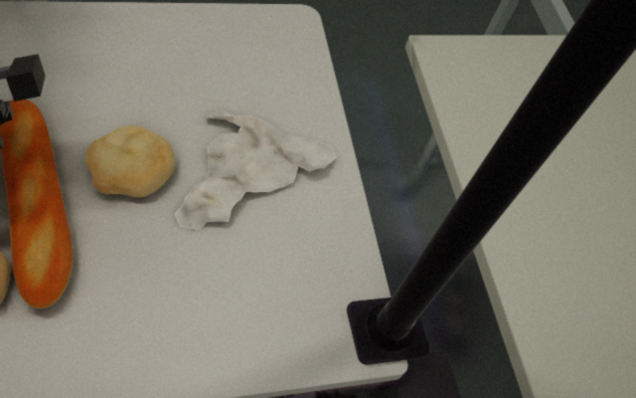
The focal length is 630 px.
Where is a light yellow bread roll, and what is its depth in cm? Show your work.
Pixel: (119, 155)
Edges: (85, 160), (174, 160)
Span in pixels = 174 - 85 = 89 px
True span ≈ 10.5 cm
Depth = focal length · true span / span in pixels = 630 · 10.5 / 89 = 74.3 cm
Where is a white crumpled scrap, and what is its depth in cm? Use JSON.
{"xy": [268, 159], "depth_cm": 80.9}
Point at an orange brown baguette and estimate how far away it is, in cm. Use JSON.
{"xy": [42, 200], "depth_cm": 69.9}
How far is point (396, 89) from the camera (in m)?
1.981
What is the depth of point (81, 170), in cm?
77.1
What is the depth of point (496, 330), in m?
1.589
